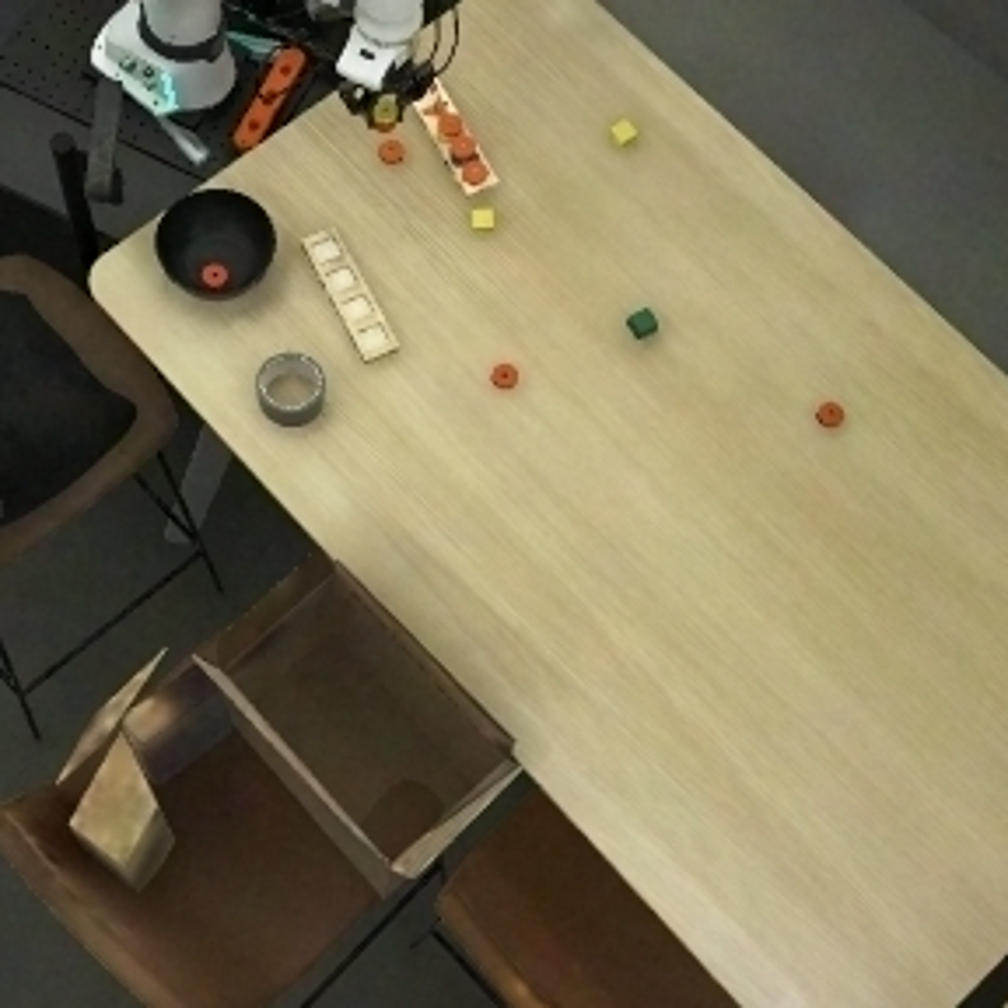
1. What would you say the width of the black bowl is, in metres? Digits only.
0.17
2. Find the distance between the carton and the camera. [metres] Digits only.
2.47
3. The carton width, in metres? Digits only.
0.41
